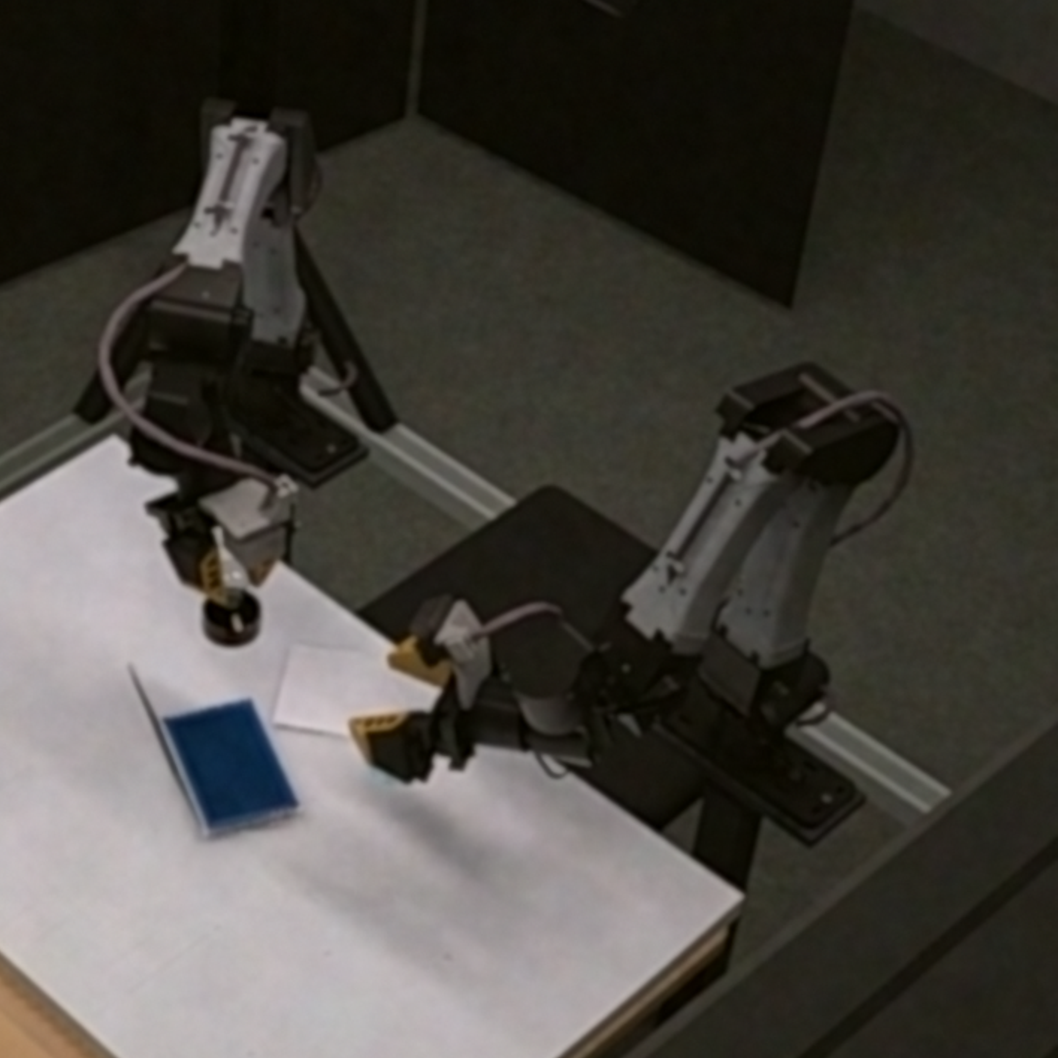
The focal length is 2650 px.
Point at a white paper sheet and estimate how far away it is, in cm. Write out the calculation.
Position in the image: (335, 695)
Edge pixels: (282, 681), (407, 702)
Apparent span = sqrt((407 - 282)^2 + (702 - 681)^2) = 127 px
Actual span: about 11.5 cm
Depth = focal length * actual span / apparent span = 2650 * 11.5 / 127 = 240.0 cm
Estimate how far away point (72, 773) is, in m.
2.318
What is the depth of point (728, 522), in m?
2.090
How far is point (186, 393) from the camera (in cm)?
212.1
